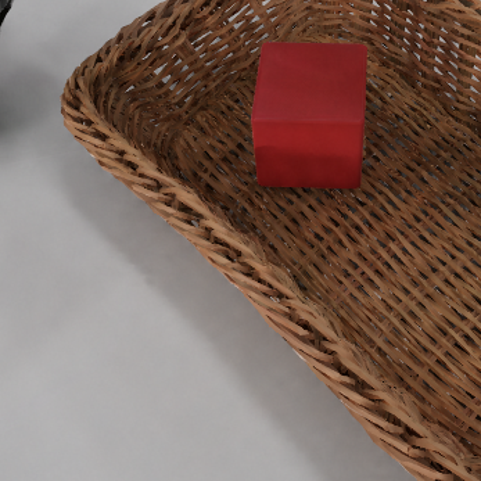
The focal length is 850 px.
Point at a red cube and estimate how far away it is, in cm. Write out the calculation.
Location: (308, 114)
Edges: (306, 186), (310, 43)
Size in pixels = sqrt((310 - 306)^2 + (186 - 43)^2) = 143 px
Physical size ≈ 6.7 cm
Distance = focal length * physical size / size in pixels = 850 * 6.7 / 143 = 39.8 cm
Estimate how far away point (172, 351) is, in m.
0.381
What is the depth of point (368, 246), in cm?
38.9
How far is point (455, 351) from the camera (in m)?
0.351
